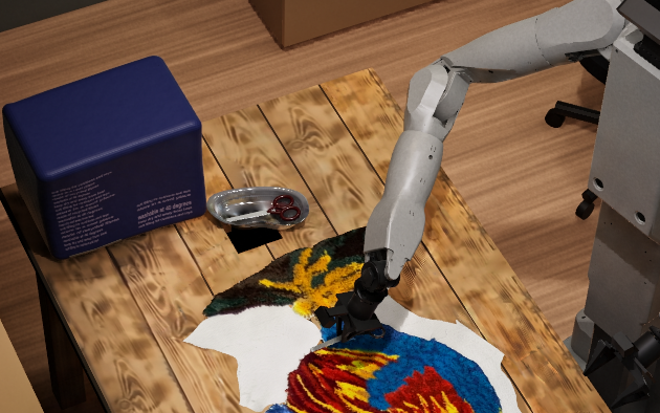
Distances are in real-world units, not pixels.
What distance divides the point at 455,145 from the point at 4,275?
136.3cm

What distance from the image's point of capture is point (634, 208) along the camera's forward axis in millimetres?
3938

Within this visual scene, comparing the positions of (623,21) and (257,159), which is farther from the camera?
(257,159)

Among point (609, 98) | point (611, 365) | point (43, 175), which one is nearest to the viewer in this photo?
point (609, 98)

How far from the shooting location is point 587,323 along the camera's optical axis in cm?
475.4

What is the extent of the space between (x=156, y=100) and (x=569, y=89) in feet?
6.253

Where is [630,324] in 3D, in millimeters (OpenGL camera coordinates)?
(666, -262, -4273)

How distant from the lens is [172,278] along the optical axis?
4358 millimetres

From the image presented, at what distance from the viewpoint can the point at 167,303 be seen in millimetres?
4309

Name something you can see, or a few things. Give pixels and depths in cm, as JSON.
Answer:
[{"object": "red-handled scissors", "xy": [277, 207], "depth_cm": 447.2}]

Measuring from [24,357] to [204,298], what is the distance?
95.7 cm

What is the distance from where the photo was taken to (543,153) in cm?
563.6

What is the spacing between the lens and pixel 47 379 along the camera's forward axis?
5050 mm

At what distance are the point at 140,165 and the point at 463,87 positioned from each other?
73.2 cm

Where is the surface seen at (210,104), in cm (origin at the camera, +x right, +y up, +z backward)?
(-35.8, 30.5, -573.8)

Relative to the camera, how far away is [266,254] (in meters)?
4.412

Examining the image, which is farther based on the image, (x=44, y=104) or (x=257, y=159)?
(x=257, y=159)

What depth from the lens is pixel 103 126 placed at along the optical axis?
4212mm
